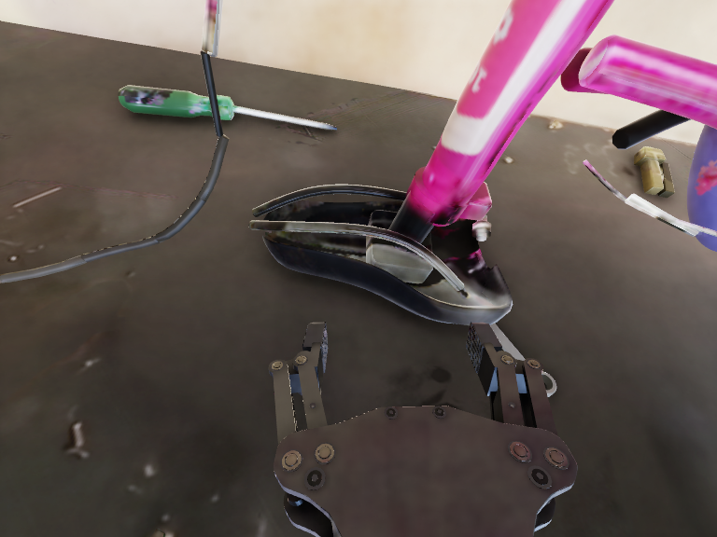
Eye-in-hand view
<question>Is the cable at (211, 24) found on the right side of the jaws from the camera's view? Answer in JSON.</question>
<answer>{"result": false}</answer>
<question>What lateral correction lines the TCP up with the green handled screwdriver at (197, 105) (cm)? Answer in JSON. Use signs: + is right.</question>
<answer>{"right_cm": -16.4}</answer>
<question>How far up or down in the gripper frame must the TCP shift to be aligned with the cable at (211, 24) (cm)? Answer in JSON. Count up as positive.</question>
<answer>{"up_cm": 12.9}</answer>
<question>displacement to the spot at (183, 218), fingertip origin, gripper axes
I need it in cm. Answer in JSON. Count right and up and forward as positive.</question>
<answer>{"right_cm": -11.2, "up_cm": 4.9, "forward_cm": 3.2}</answer>
<question>In which lateral direction, left or right, does the spot at (411, 305) sit relative to the gripper? Answer in JSON.</question>
<answer>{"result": "right"}</answer>
